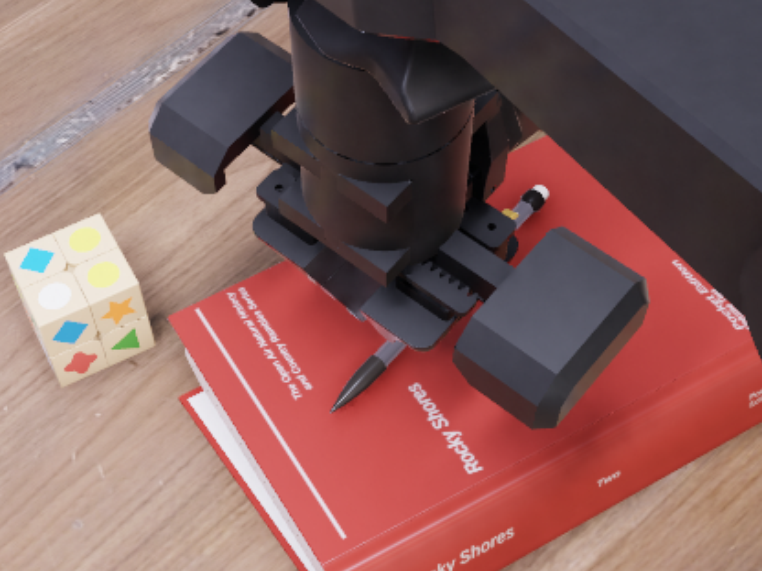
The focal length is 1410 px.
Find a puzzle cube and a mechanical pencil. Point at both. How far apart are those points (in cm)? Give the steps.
Puzzle cube: at (90, 321), depth ≈ 63.7 cm
Mechanical pencil: at (389, 352), depth ≈ 59.3 cm
Gap across the image ≈ 12.9 cm
Depth gap = 63.7 − 59.3 = 4.4 cm
Total distance = √(gap across the image² + depth gap²) = √(12.9² + 4.4²) = 13.6 cm
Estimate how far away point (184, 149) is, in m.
0.524
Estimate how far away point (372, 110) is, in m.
0.412
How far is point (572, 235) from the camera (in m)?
0.485
